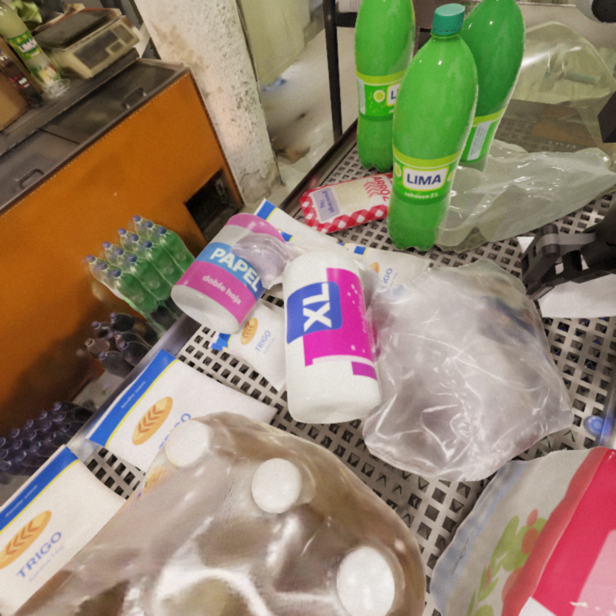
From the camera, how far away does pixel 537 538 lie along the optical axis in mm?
203

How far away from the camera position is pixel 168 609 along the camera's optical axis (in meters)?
0.201

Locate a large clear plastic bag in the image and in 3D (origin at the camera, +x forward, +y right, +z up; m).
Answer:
(473, 322), at (0.433, 0.219, -0.020)

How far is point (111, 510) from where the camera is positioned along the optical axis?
42.3 cm

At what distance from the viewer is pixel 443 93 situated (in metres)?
0.373

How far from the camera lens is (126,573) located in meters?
0.213

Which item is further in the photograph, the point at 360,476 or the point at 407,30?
the point at 407,30

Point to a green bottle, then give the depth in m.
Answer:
(431, 156), 0.432 m

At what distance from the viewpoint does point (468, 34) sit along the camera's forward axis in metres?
0.412

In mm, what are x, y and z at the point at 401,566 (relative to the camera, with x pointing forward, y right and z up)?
(188, 54, -148)

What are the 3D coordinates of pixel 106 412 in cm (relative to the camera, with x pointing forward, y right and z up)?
(49.8, -30.7, -15.9)

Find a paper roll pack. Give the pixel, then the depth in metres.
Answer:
(328,354), 0.334 metres

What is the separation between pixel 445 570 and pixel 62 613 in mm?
327

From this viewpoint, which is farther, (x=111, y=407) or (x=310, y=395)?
(x=111, y=407)

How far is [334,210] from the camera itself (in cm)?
64.8

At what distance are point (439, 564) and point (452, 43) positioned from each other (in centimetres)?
56.3

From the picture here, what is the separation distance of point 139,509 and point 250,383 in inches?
11.95

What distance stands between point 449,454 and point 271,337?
24.1 cm

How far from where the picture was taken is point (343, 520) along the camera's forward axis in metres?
0.203

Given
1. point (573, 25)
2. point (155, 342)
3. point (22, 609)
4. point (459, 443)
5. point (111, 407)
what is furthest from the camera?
point (155, 342)
